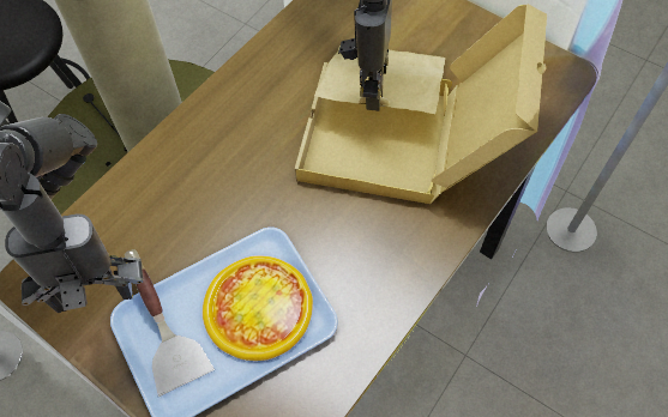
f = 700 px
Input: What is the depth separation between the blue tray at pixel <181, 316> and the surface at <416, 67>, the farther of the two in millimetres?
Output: 199 millimeters
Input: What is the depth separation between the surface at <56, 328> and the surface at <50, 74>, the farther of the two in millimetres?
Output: 1206 millimeters
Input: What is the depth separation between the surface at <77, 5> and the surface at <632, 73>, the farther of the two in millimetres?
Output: 1110 millimeters
